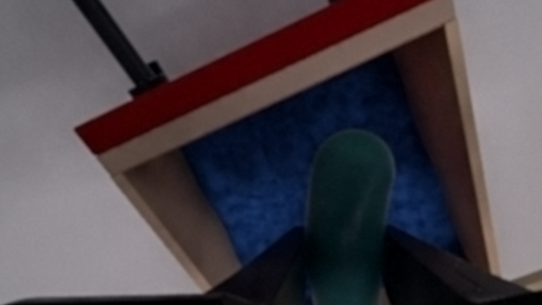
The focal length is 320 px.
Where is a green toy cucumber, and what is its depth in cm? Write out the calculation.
Location: (338, 266)
Opposite edges: (305, 232), (382, 239)
Apparent size = sqrt((382 - 305)^2 + (239 - 232)^2) = 77 px
Actual size: about 2.2 cm
Depth = focal length * actual size / apparent size = 320 * 2.2 / 77 = 9.1 cm
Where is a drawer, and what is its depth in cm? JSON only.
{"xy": [148, 149], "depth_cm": 9.3}
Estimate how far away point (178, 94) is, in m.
0.087
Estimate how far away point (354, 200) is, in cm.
8.2
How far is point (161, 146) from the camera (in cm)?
9.3
